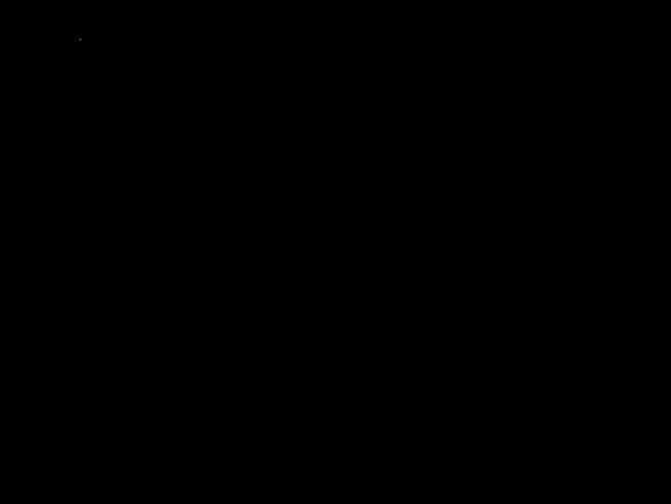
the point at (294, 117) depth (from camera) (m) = 3.82
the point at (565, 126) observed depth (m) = 3.67
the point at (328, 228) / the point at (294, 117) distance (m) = 0.17
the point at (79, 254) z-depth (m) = 4.06
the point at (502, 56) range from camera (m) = 3.65
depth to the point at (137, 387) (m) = 4.13
